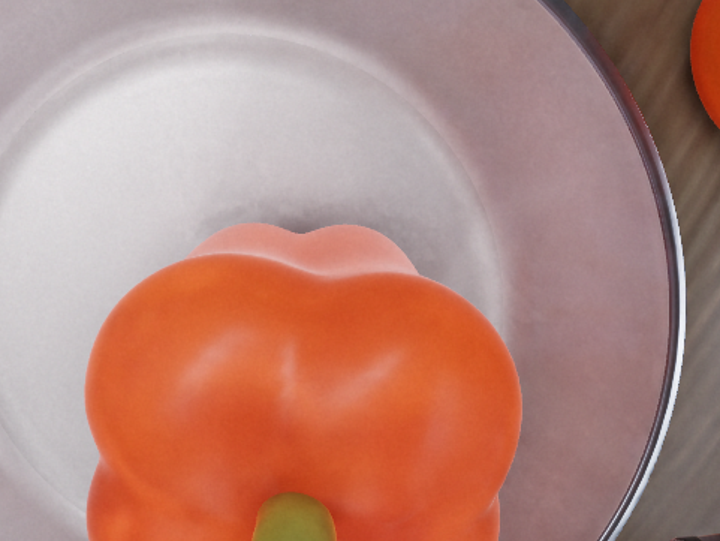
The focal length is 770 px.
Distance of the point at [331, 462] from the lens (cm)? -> Roughly 6.7 cm
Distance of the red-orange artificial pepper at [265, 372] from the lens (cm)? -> Roughly 6.7 cm
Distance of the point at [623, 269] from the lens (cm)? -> Roughly 10.8 cm
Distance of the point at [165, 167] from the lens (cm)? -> Roughly 11.9 cm
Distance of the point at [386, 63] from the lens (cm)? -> Roughly 11.4 cm
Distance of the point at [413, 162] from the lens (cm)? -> Roughly 12.0 cm
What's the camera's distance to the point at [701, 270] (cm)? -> Roughly 12.8 cm
